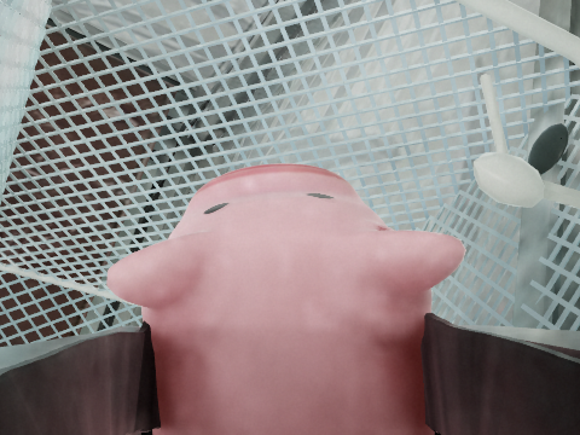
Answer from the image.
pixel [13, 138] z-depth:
20.3 cm
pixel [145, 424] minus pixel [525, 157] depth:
-9.9 cm
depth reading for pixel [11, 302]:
46.6 cm
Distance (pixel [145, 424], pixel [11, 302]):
40.6 cm
